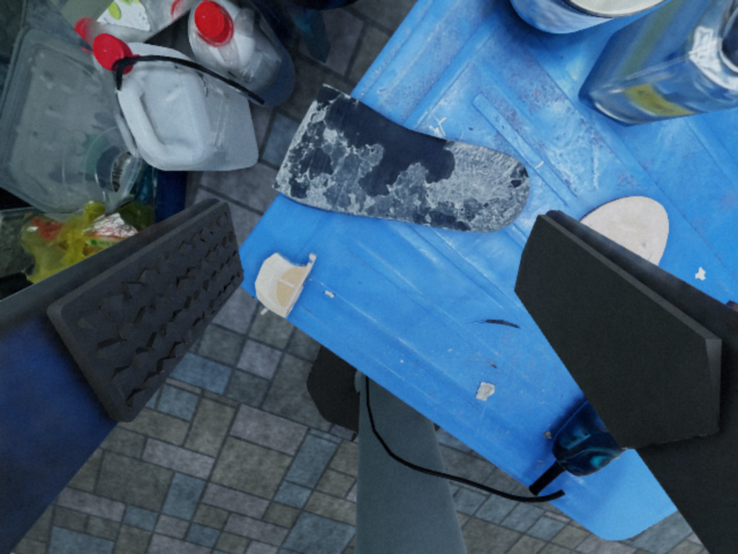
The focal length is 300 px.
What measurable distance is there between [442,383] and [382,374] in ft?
0.22

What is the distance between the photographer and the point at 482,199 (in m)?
0.26

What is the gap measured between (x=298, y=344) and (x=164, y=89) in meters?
0.66

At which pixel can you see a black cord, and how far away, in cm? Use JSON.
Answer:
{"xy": [439, 474], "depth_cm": 38.2}

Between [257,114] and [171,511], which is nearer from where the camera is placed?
[257,114]

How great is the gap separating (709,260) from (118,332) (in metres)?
0.44

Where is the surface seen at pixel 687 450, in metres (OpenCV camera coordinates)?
(0.044, 0.024, 0.042)

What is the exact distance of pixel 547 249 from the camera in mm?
74

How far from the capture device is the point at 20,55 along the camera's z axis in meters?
0.56

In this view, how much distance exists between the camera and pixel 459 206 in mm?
264

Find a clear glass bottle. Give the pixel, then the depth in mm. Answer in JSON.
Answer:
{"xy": [659, 79], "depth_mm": 177}

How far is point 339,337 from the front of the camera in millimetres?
315

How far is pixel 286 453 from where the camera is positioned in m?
1.03

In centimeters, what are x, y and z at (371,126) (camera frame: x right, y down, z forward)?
(0.2, -12.1, 24.3)

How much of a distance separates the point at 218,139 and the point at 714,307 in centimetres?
61.4

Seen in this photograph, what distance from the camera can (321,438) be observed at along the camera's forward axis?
3.308 feet

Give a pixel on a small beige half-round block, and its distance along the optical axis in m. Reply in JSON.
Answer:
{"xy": [270, 284], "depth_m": 0.287}

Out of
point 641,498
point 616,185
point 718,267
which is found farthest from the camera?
point 641,498

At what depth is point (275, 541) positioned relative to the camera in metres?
1.19
